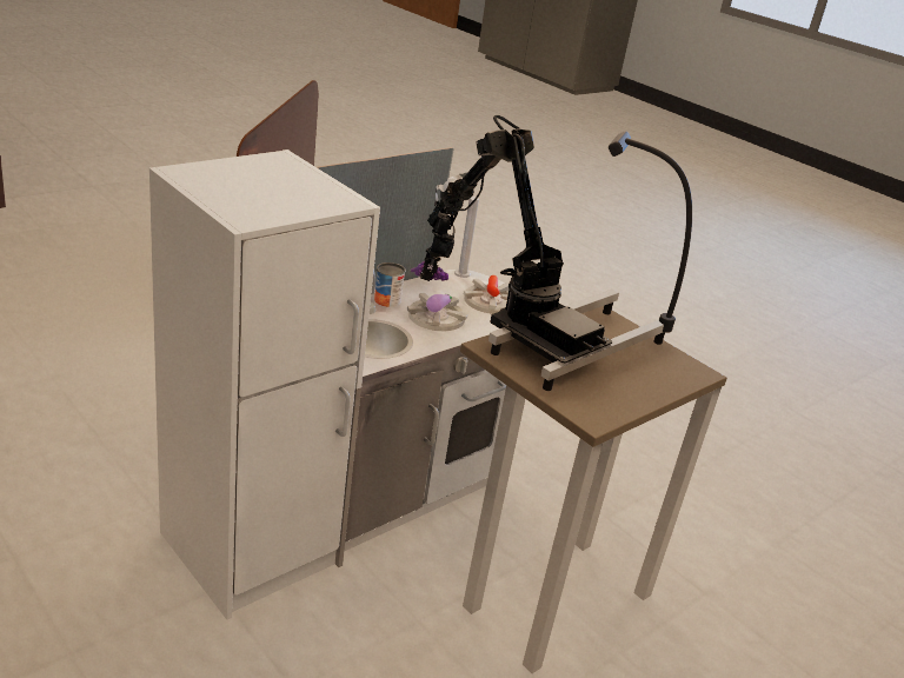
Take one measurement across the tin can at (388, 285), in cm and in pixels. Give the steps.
True size ≈ 10.3 cm
Edge pixels: (385, 305), (392, 262)
Size in pixels = √((392 − 385)² + (305 − 262)²) = 44 px
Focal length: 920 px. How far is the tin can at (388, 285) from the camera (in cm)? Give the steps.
Distance = focal length × true size ÷ size in pixels = 920 × 10.3 ÷ 44 = 215.4 cm
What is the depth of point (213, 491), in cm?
178.5
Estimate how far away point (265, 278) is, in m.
1.545
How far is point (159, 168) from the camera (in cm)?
165.4
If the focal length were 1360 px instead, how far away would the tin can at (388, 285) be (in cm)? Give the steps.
Distance = focal length × true size ÷ size in pixels = 1360 × 10.3 ÷ 44 = 318.4 cm
